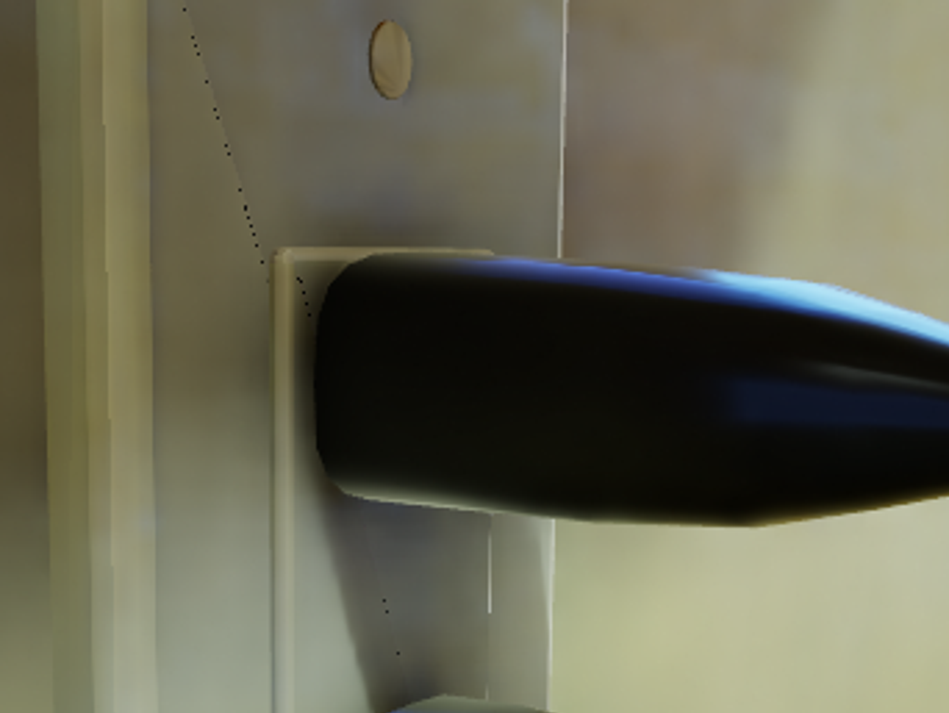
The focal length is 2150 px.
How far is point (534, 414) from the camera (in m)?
0.154
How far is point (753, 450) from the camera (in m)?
0.150
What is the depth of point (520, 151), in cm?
19.1
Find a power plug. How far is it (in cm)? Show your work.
Location: (406, 417)
Opposite edges: (751, 526), (765, 277)
Span in pixels = sqrt((765 - 751)**2 + (526 - 277)**2) = 249 px
Real span ~ 1.8 cm
Distance from the camera = focal length * real span / span in pixels = 2150 * 1.8 / 249 = 15.5 cm
